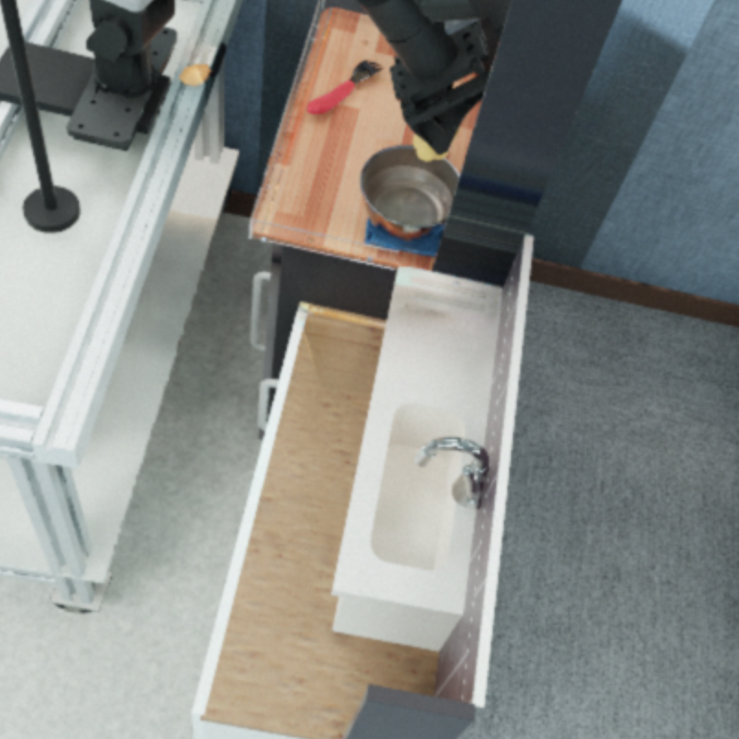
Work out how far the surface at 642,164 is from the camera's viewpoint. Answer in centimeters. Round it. approx. 154 cm
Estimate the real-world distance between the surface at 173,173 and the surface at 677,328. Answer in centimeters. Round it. approx. 106 cm
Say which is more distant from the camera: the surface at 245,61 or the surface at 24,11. the surface at 245,61
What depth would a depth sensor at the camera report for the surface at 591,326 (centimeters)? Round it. approx. 180 cm
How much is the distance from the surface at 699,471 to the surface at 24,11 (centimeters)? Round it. approx. 125 cm
